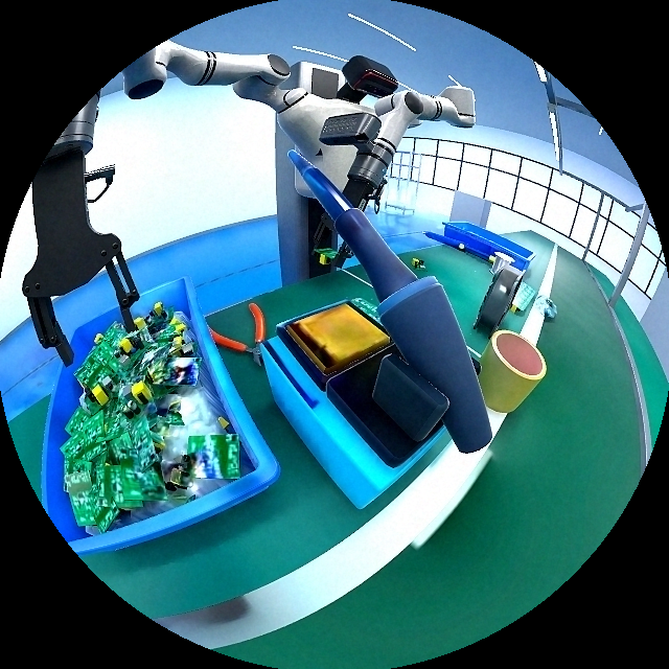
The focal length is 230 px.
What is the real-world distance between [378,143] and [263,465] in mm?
429

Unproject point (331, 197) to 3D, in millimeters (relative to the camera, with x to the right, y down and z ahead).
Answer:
(-2, -84, 125)

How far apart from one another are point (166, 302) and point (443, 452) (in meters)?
0.45

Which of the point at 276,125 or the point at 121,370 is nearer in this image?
the point at 121,370

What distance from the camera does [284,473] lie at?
191 mm

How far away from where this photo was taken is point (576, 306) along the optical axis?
1.766 feet

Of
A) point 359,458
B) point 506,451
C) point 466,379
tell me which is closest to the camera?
point 466,379

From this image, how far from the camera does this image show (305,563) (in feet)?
0.41

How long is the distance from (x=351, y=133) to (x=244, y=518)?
438 mm

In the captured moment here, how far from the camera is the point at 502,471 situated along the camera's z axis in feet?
0.62

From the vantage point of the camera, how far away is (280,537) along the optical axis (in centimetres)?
14.2

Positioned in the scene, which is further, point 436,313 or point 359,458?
point 359,458

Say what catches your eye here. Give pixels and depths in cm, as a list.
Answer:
- light blue box (283,377): 16.8 cm
- blue desoldering pump (446,241): 73.8 cm
- blue soldering iron (386,283): 11.1 cm
- circuit board (128,346): 20.2 cm
- blue bin (493,245): 61.7 cm

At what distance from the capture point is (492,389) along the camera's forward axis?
23.4cm

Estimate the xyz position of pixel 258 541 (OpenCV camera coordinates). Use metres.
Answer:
(-0.065, 0.178, 0.136)

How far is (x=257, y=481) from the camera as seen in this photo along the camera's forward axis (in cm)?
12.0

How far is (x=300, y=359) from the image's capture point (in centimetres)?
17.2

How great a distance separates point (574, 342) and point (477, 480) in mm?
522
